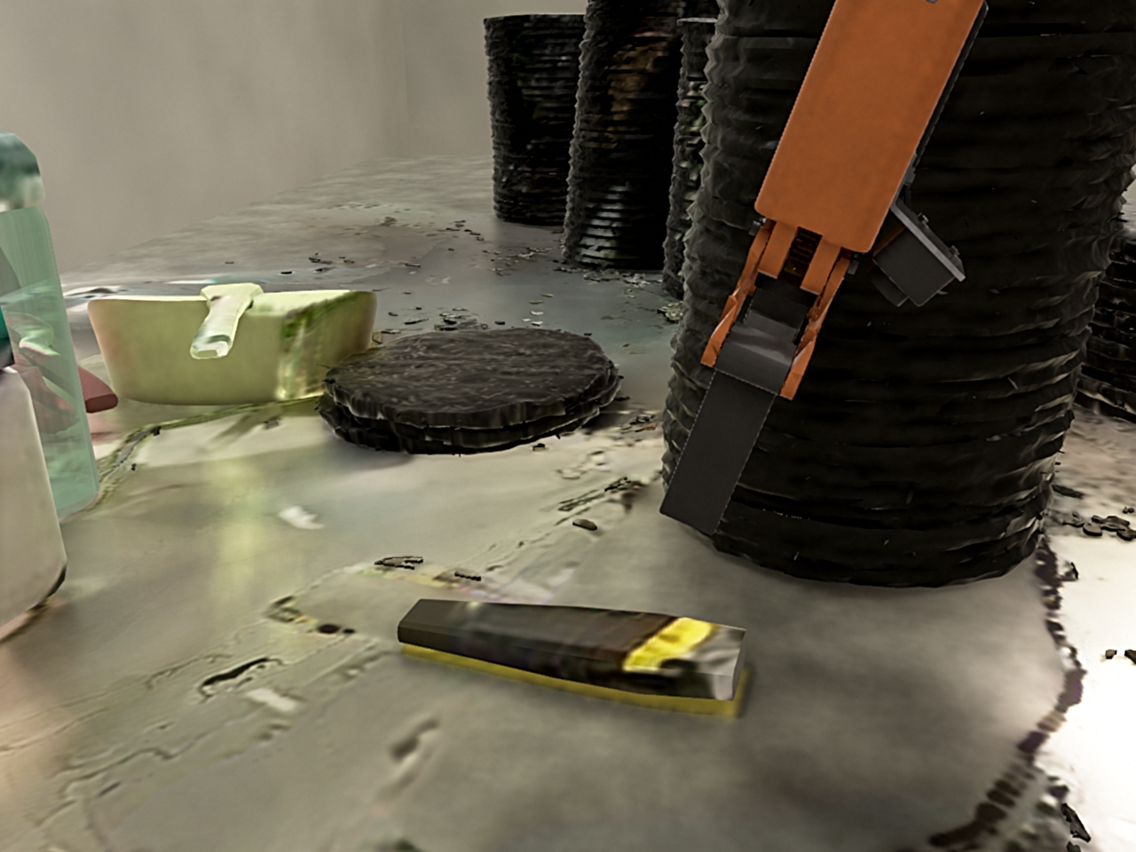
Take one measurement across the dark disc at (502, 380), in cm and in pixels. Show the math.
Physical size ≈ 19.9 cm
Edge pixels: (324, 380), (607, 380)
Apparent size = 607 - 324 = 283 px
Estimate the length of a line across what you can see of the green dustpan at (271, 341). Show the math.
Physical size ≈ 19.9 cm
Edge pixels: (101, 353), (371, 335)
Apparent size = √((371 - 101)² + (353 - 335)²) = 271 px
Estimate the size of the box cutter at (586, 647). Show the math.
Physical size ≈ 15.3 cm
Edge pixels: (396, 631), (744, 661)
Apparent size = √((744 - 396)² + (661 - 631)²) = 349 px
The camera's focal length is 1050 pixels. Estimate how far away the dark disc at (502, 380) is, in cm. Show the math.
Depth = focal length × physical size / apparent size = 1050 × 19.9 / 283 = 73.8 cm
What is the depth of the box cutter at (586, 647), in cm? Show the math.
Depth = focal length × physical size / apparent size = 1050 × 15.3 / 349 = 46.0 cm
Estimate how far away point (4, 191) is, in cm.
54.4
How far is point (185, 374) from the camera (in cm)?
76.7
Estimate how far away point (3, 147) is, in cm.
54.6
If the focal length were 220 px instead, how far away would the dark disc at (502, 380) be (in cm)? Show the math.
Depth = focal length × physical size / apparent size = 220 × 19.9 / 283 = 15.5 cm
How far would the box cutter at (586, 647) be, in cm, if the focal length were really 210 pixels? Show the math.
Depth = focal length × physical size / apparent size = 210 × 15.3 / 349 = 9.2 cm
